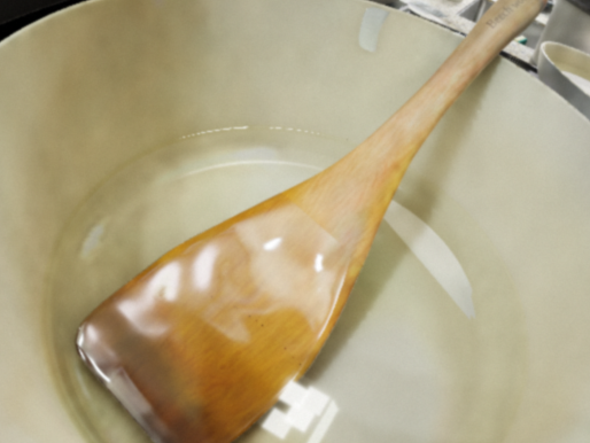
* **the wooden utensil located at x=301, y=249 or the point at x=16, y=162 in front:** the point at x=16, y=162
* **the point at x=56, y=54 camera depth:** 14.2 cm
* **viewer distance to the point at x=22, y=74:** 12.6 cm
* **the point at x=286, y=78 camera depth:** 23.6 cm
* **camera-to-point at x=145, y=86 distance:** 19.7 cm
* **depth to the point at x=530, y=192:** 18.8 cm
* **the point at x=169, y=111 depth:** 21.8 cm
